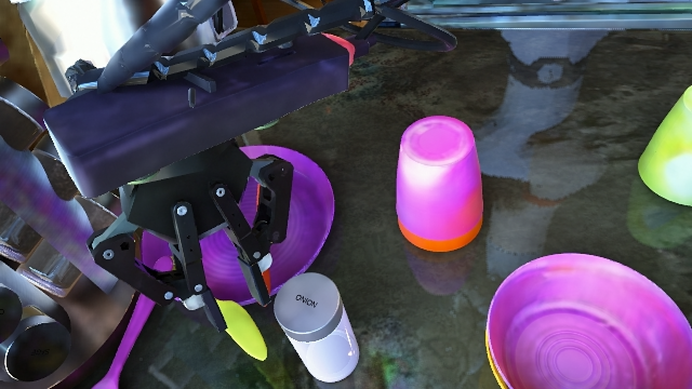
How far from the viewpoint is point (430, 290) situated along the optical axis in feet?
1.343

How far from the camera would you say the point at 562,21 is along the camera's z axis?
0.633 meters

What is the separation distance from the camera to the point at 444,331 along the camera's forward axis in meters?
0.385

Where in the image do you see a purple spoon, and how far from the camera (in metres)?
(120,359), 0.395 metres

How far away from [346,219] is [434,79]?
0.715 feet

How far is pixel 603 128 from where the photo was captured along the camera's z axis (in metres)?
0.489

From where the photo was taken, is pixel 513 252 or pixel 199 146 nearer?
pixel 199 146

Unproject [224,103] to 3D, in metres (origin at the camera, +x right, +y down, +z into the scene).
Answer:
(-0.051, -0.038, 0.207)

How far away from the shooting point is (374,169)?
19.86 inches

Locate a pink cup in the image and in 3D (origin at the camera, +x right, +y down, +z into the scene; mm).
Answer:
(452, 173), at (79, -16, 365)

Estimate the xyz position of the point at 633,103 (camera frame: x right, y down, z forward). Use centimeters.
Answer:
(29.3, -9.3, 50.3)

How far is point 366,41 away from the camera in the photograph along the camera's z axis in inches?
10.27

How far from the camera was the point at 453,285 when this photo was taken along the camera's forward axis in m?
0.408

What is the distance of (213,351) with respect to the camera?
1.333ft

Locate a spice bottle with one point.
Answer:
(320, 363)

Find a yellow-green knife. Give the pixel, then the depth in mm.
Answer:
[241, 318], 384 mm

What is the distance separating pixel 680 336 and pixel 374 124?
0.341 m

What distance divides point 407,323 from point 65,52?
0.972 feet

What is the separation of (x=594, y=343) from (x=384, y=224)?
19.4cm

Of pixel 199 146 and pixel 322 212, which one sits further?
pixel 322 212

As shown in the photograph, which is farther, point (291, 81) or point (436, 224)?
point (436, 224)
